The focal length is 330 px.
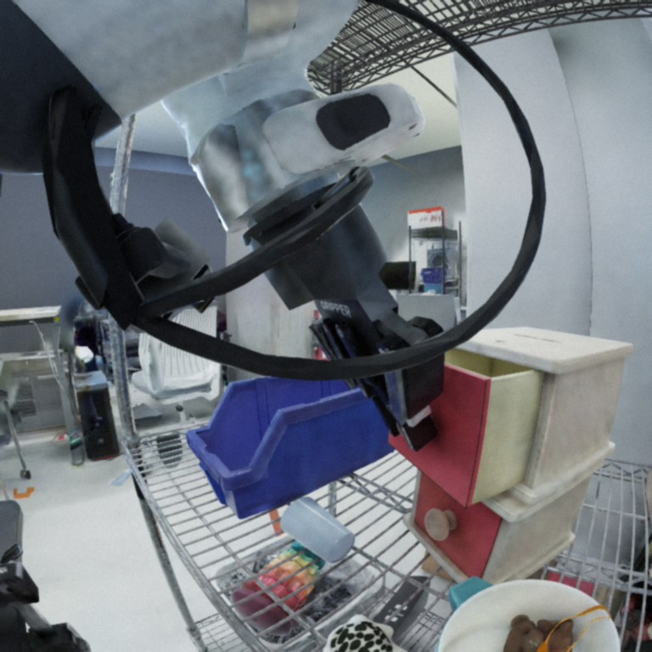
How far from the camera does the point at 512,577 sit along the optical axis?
210 mm

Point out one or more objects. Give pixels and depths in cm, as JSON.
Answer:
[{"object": "brown toy", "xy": [519, 637], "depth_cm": 13.4}, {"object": "light blue cup", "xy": [319, 536], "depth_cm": 27.1}]

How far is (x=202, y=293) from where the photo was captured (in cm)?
6.9

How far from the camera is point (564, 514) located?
0.225 m

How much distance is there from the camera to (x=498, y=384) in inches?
7.10

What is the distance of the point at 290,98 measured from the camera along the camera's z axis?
0.137 metres

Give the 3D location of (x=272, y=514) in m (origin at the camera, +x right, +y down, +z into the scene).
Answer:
(-0.234, 0.832, 1.293)

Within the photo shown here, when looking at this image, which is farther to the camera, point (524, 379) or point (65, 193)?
point (524, 379)

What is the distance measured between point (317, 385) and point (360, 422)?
0.403 ft

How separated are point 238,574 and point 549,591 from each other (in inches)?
31.64

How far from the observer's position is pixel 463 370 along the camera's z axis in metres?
0.199

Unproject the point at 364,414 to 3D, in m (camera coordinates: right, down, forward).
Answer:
(0.052, 0.118, 0.432)

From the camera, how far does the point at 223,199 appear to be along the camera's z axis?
0.156 meters

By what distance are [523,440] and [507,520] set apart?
6.2 cm

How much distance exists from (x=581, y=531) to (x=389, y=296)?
1.393m

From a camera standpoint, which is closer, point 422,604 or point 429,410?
point 429,410

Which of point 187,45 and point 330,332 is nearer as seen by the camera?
point 187,45

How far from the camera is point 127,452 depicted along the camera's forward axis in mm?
453
